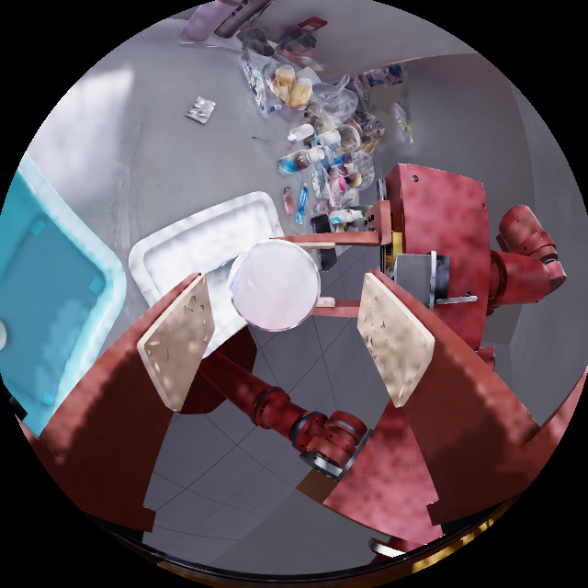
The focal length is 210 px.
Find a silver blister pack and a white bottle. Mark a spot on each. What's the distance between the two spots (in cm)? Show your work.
Silver blister pack: pixel (201, 116), depth ≈ 27.3 cm
White bottle: pixel (264, 297), depth ≈ 7.4 cm
Difference across the image ≈ 38.3 cm
Depth difference = 27.3 - 7.4 = 19.9 cm
Total distance = sqrt(difference across the image^2 + depth difference^2) = sqrt(38.3^2 + 19.9^2) = 43.2 cm
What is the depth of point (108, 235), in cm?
21.4
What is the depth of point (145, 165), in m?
0.233
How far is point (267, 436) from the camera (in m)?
1.571
